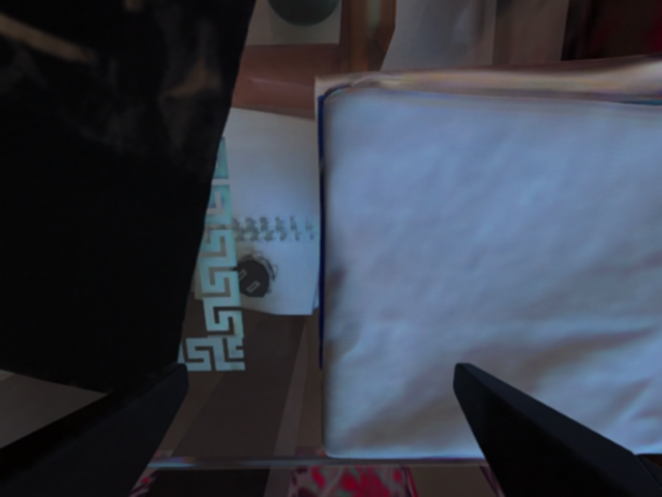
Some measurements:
[request] How far must the end effector move forward until its tips are level with the surface at column 31, row 225?
[reply] About 11.2 centimeters
[request] How far must the end effector move forward until its tips are level with the surface at column 649, row 448?
[reply] About 6.6 centimeters
[request] How far must the end effector move forward until its tips are level with the surface at column 568, row 72?
[reply] About 9.9 centimeters
